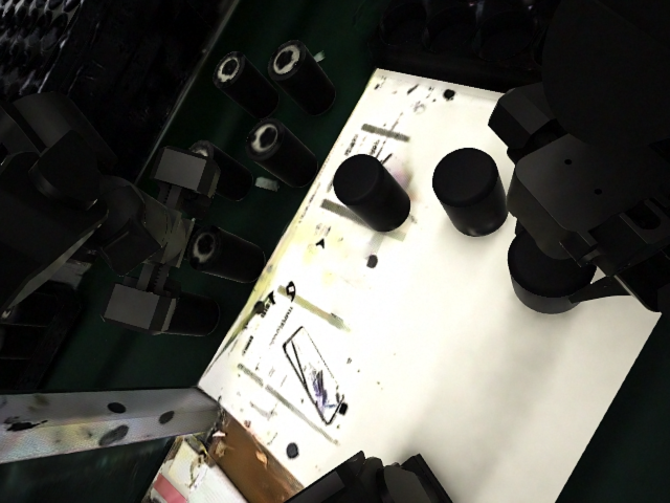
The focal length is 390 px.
The estimated distance from the white post near (62, 416) to the spot at pixel (261, 39) is 65.5 cm.
The estimated depth of the spot at pixel (261, 39) from the camera is 71.8 cm.
Looking at the spot at pixel (188, 346) and the black cylinder near (468, 177), the camera sits closer to the black cylinder near (468, 177).
